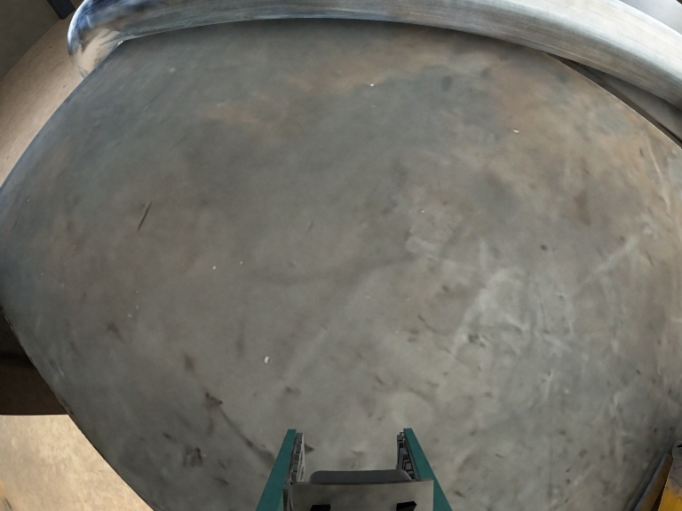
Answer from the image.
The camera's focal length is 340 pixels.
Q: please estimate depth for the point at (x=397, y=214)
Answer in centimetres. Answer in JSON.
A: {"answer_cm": 24.9}
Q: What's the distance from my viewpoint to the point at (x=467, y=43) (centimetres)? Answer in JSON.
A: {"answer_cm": 31.2}
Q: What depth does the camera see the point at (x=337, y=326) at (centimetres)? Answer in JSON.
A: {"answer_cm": 22.5}
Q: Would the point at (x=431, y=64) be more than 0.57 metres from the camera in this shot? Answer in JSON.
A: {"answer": false}
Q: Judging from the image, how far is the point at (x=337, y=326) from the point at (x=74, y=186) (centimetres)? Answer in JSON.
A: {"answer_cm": 32.1}
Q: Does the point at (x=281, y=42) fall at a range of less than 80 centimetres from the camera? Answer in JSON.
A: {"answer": true}
